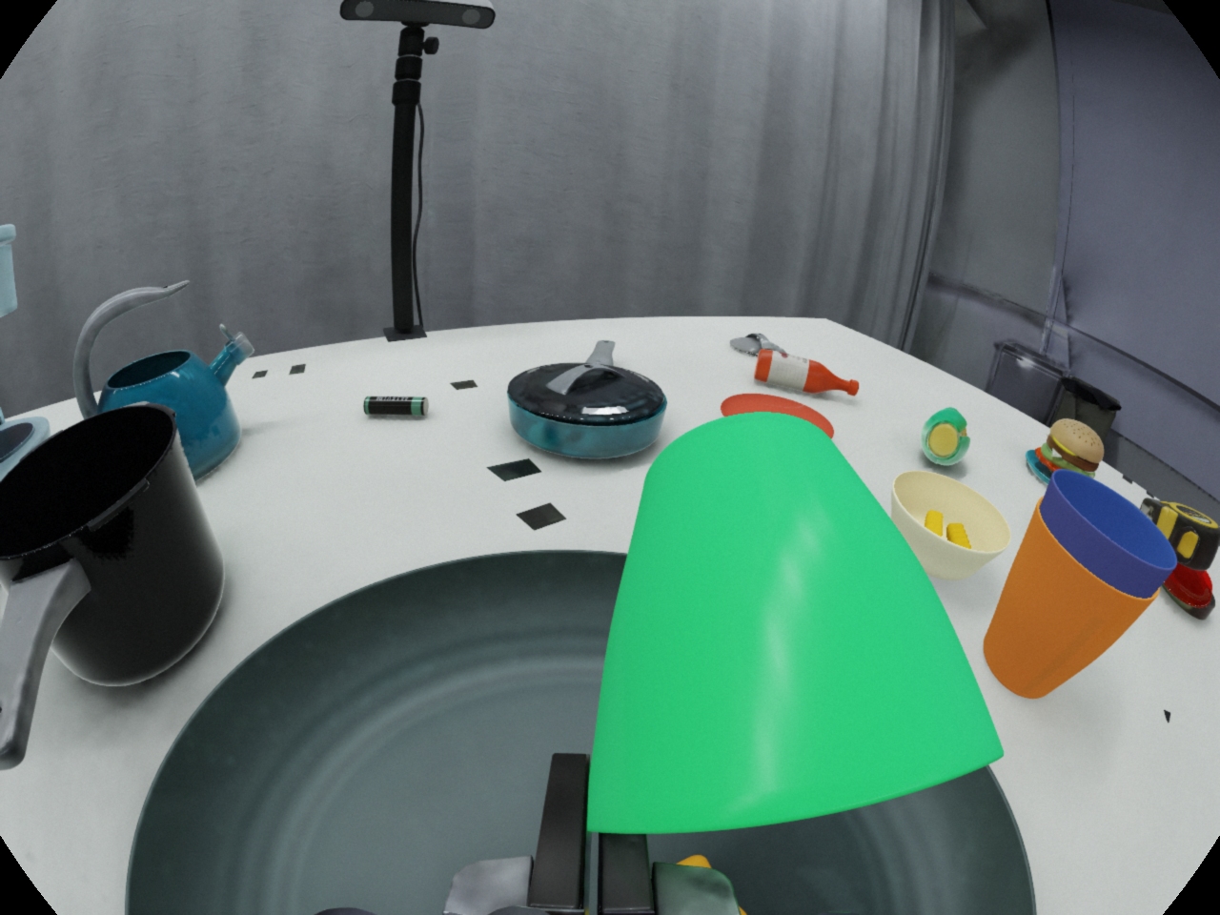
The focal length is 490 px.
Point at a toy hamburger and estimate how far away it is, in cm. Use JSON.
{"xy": [1075, 433], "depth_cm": 33.2}
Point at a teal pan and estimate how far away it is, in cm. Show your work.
Position in the image: (585, 437)
Edge pixels: (511, 423), (661, 426)
Apparent size = √((661 − 511)² + (426 − 423)²) = 150 px
Real size ≈ 10.1 cm
Distance = focal length × real size ÷ apparent size = 490 × 10.1 ÷ 150 = 33.0 cm
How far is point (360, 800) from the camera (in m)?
0.113
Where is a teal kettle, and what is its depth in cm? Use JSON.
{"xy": [176, 386], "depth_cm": 23.2}
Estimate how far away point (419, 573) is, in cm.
16.7
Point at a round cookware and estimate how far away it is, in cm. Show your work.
Position in the image: (539, 387)
Edge pixels: (508, 393), (663, 393)
Apparent size = 663 − 508 = 155 px
Real size ≈ 10.9 cm
Distance = focal length × real size ÷ apparent size = 490 × 10.9 ÷ 155 = 34.5 cm
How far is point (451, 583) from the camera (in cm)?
17.2
